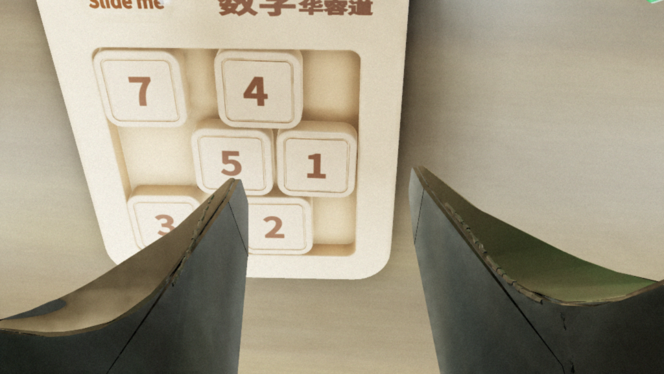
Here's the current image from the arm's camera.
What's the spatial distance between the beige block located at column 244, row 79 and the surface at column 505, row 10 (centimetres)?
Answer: That's roughly 8.7 centimetres.
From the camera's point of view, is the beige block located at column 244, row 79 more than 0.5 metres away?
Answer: no
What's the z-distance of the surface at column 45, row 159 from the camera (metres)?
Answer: 0.238 metres.
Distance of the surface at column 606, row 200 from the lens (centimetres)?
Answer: 24.2 centimetres or so.
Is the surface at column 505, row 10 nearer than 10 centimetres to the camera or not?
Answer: no
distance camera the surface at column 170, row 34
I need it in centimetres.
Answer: Its depth is about 19.4 centimetres.
